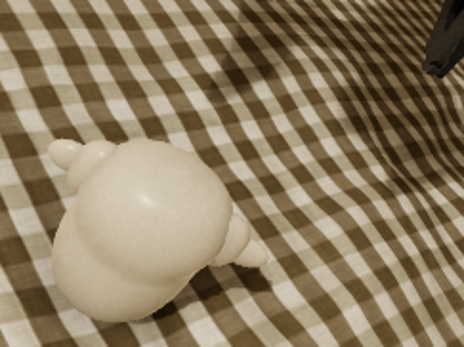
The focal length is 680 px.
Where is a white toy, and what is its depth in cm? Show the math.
Pixel: (105, 244)
Opposite edges: (57, 231), (247, 225)
Apparent size = √((247 − 57)² + (231 − 225)²) = 190 px
Physical size ≈ 5.9 cm
Distance from the camera = focal length × physical size ÷ apparent size = 680 × 5.9 ÷ 190 = 21.1 cm
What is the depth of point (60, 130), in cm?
26.5
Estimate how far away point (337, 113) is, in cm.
36.0
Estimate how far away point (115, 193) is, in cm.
19.3
